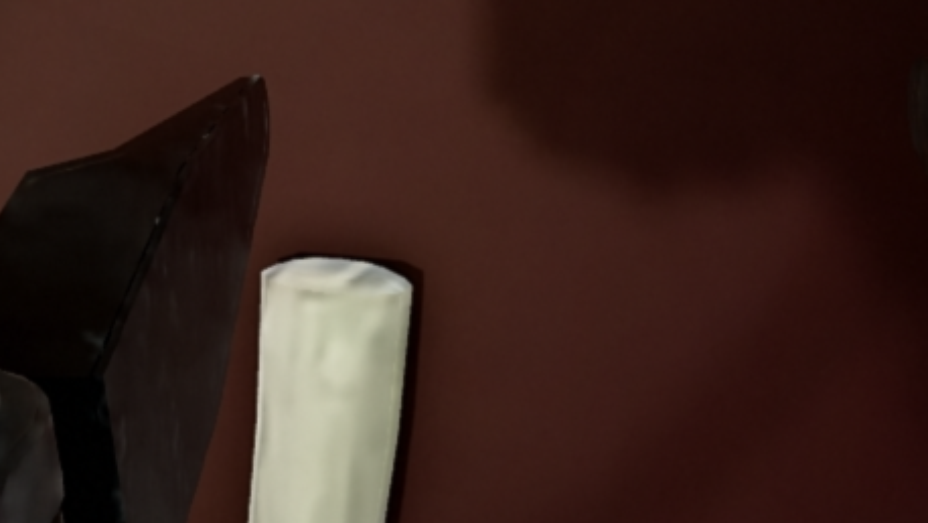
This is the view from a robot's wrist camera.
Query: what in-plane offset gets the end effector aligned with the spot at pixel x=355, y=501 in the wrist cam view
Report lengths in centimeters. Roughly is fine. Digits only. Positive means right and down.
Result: [-3, 11]
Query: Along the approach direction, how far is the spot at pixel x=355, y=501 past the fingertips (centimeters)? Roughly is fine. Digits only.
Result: 7
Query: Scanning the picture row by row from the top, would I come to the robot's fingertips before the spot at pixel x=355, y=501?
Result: yes
